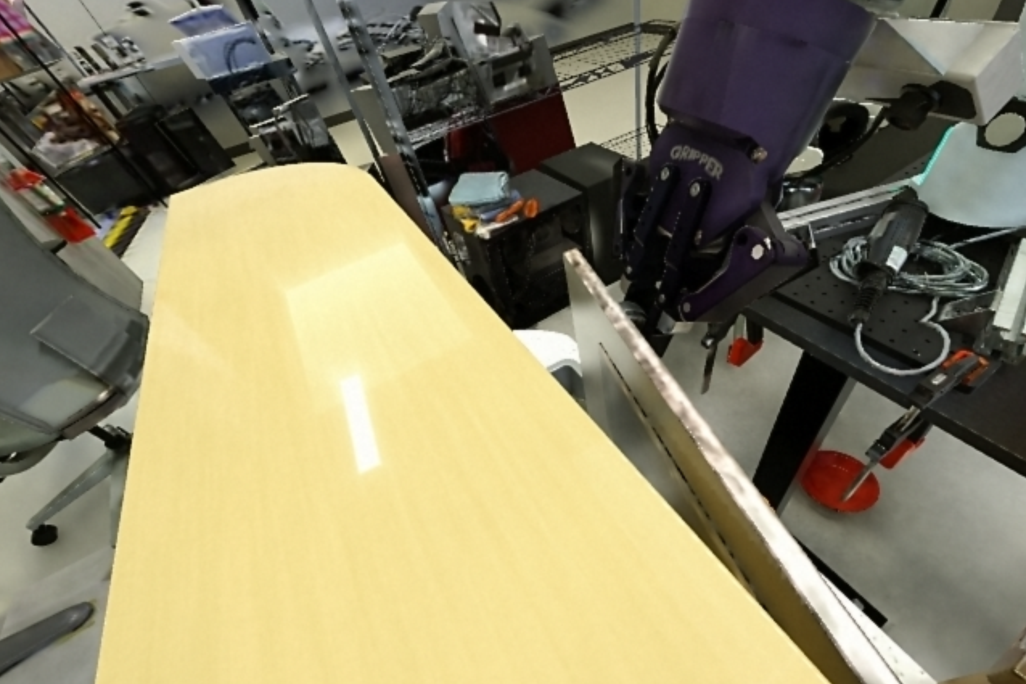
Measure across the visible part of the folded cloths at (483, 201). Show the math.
Physical span ≈ 21.2 cm
Opposite edges: (457, 220), (509, 184)
Apparent span = sqrt((509 - 457)^2 + (220 - 184)^2) = 63 px
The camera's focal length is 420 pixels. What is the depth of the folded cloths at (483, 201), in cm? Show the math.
Distance from the camera = focal length * physical span / apparent span = 420 * 21.2 / 63 = 141.3 cm
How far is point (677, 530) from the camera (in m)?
0.116
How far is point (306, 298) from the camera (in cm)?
22.5
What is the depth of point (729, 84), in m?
0.166
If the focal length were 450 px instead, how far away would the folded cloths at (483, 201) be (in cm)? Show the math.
Distance from the camera = focal length * physical span / apparent span = 450 * 21.2 / 63 = 151.4 cm
